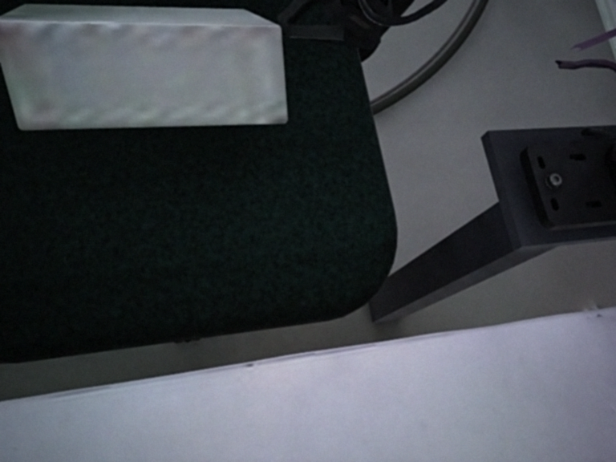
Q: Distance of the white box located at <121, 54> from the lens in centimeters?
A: ~40.3 centimetres
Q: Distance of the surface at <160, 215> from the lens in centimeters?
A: ~51.5 centimetres
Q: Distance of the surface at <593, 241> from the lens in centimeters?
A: ~46.6 centimetres
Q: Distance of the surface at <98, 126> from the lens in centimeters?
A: ~42.0 centimetres
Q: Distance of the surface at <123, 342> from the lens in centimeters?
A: ~49.4 centimetres
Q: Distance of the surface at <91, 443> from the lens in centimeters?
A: ~33.9 centimetres
